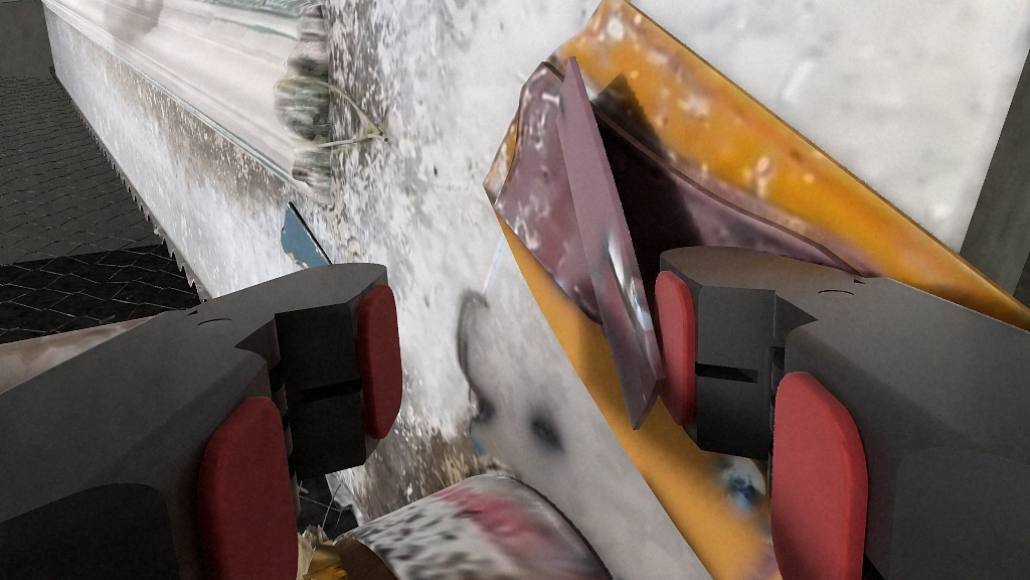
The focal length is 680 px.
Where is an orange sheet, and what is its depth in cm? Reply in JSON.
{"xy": [860, 223], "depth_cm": 16.6}
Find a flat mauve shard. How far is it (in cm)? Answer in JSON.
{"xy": [638, 327], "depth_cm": 17.6}
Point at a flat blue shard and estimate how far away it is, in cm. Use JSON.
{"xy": [299, 243], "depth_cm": 52.3}
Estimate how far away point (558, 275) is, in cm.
26.0
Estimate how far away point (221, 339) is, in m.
0.12
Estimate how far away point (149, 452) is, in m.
0.08
